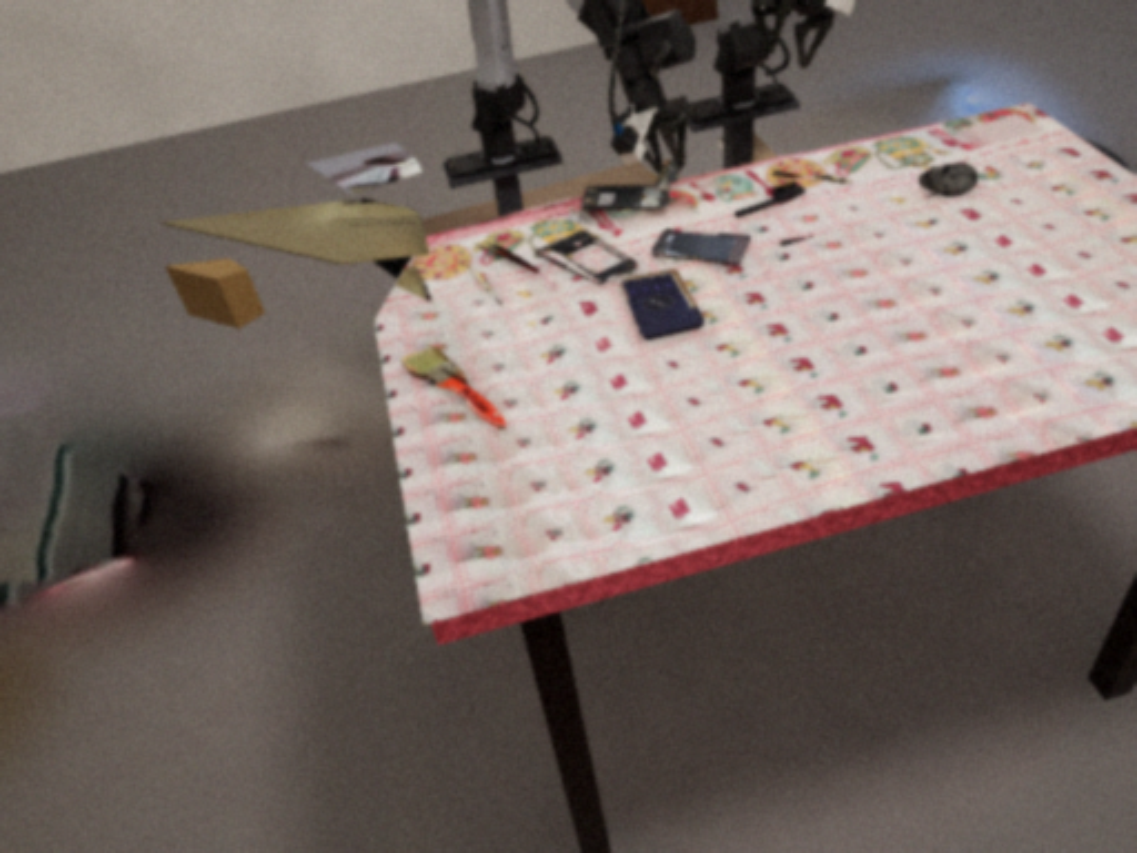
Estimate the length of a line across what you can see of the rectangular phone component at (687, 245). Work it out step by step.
Real size ~ 14.2 cm
Edges: (655, 243), (745, 250)
Size in pixels = sqrt((745 - 655)**2 + (250 - 243)**2) = 90 px
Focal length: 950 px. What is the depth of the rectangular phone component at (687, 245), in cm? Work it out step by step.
Distance = focal length * real size / size in pixels = 950 * 14.2 / 90 = 149.9 cm
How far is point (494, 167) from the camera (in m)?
1.706
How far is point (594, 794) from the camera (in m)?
1.468
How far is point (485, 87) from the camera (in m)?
1.607
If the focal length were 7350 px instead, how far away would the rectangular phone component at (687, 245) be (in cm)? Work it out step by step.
Distance = focal length * real size / size in pixels = 7350 * 14.2 / 90 = 1159.7 cm
